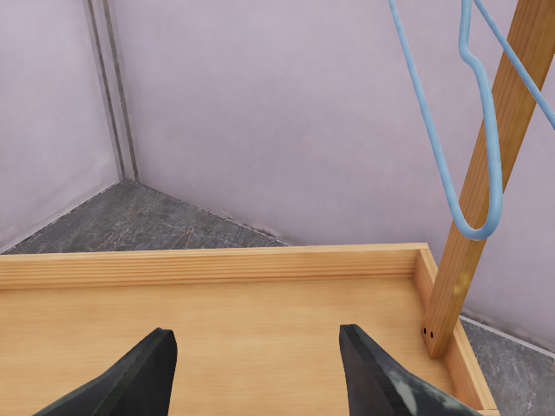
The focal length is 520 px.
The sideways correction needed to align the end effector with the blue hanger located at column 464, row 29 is 80 mm to the right.
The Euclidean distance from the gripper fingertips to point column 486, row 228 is 79 mm.
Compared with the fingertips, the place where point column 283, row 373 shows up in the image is lower.
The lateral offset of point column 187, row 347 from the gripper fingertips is 82 mm to the left.
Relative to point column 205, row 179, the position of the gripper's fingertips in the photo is lower.
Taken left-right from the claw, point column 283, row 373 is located 18 mm to the right.
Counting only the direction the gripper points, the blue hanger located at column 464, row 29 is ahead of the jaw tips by 106 mm.
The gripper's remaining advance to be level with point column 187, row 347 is 221 mm.
